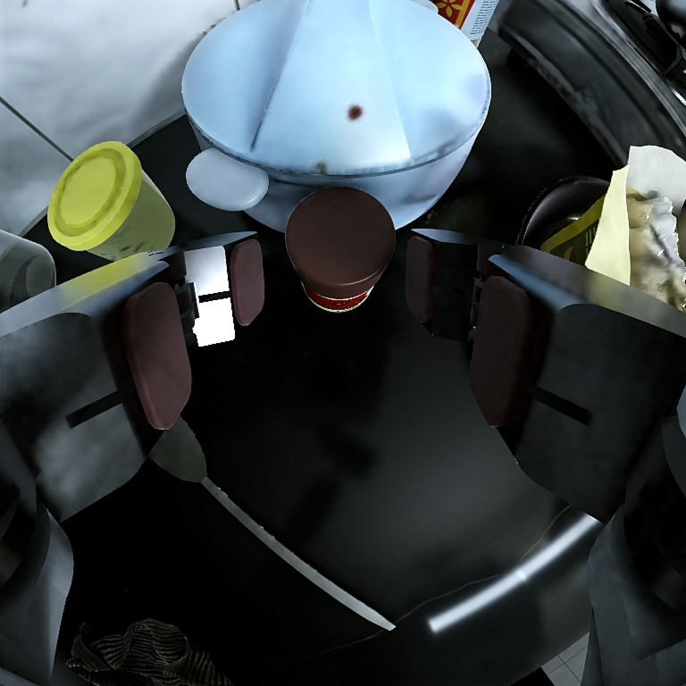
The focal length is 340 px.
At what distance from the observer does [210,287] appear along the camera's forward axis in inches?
4.08

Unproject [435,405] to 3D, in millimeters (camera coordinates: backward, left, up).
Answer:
(-250, -71, -48)

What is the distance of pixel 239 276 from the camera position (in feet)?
0.36

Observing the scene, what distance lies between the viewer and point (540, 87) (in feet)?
0.91

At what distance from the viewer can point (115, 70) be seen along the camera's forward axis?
0.17 meters

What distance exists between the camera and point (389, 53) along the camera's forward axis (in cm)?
14.3

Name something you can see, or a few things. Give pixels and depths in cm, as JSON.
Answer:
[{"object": "spatula", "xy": [185, 448], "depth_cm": 23.9}]

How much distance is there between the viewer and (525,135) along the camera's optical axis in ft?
0.89

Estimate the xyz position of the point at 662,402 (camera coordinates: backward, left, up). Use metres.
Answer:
(-0.032, -0.045, -0.008)

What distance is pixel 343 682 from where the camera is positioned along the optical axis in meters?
0.23

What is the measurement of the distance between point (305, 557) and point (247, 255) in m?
0.24

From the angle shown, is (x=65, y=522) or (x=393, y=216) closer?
(x=393, y=216)

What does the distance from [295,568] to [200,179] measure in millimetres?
286

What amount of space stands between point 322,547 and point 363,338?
173mm

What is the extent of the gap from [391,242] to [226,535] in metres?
0.25

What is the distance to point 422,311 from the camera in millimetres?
116

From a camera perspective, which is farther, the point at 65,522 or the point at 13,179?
the point at 65,522

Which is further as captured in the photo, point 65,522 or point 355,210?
point 65,522
